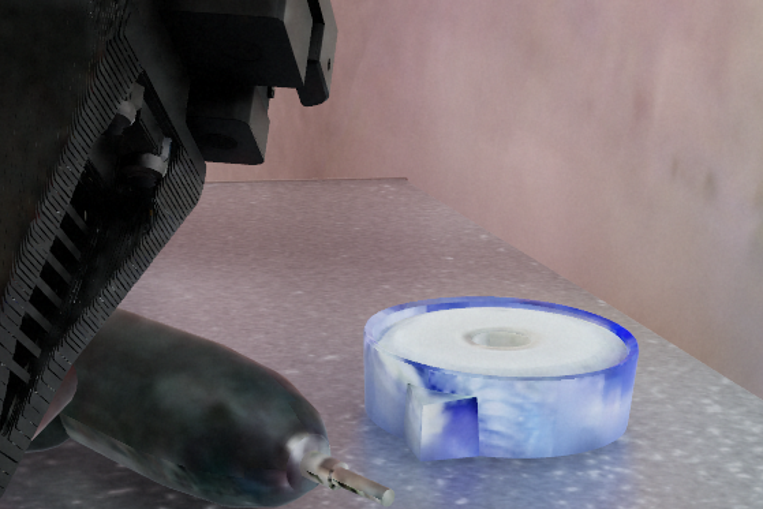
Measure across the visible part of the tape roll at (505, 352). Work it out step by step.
Physical span ≈ 8.9 cm
Edges: (364, 380), (635, 373)
Span in pixels = √((635 − 364)² + (380 − 373)²) = 271 px
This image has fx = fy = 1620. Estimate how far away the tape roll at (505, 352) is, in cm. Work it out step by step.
Distance from the camera = focal length × physical span / span in pixels = 1620 × 8.9 / 271 = 53.2 cm
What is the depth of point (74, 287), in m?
0.267
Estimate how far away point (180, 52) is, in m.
0.267
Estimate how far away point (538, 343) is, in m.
0.541
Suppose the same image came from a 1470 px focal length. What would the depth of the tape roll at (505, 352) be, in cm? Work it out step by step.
Distance from the camera = focal length × physical span / span in pixels = 1470 × 8.9 / 271 = 48.3 cm
